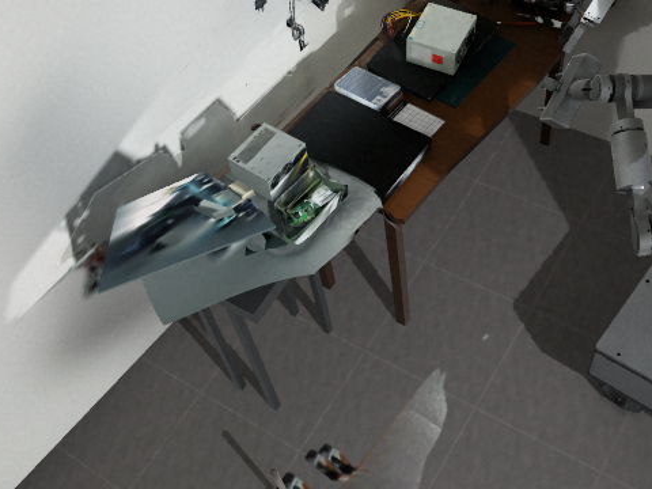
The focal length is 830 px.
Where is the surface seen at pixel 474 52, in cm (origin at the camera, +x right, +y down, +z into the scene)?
(43.0, -55.7, 244.0)

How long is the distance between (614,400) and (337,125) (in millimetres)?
1151

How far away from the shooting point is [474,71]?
2.42 metres

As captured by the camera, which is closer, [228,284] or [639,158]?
[639,158]

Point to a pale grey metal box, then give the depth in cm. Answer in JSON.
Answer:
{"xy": [440, 29], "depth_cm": 236.9}

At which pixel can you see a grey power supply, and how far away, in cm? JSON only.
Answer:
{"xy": [268, 152], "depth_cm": 208.6}

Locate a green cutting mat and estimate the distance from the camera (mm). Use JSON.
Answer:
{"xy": [473, 68], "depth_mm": 2429}

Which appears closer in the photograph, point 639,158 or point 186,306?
point 639,158

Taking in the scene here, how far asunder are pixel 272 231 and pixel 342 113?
46.7 cm

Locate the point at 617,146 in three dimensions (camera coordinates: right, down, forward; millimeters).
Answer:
(585, -198, 1705)

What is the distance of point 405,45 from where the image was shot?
2.47 meters

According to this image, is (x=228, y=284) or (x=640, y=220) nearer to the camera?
(x=640, y=220)

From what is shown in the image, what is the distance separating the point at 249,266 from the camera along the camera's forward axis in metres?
2.01

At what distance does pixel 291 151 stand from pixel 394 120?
1.346 feet

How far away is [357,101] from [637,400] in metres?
1.12

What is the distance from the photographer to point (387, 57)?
2.45 metres

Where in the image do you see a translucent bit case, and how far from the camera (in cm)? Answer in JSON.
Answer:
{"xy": [361, 91], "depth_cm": 236.7}

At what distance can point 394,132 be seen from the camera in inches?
89.72

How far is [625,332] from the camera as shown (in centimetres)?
226.0

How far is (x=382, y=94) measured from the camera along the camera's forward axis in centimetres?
235.0

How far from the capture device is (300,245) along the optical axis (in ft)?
6.73
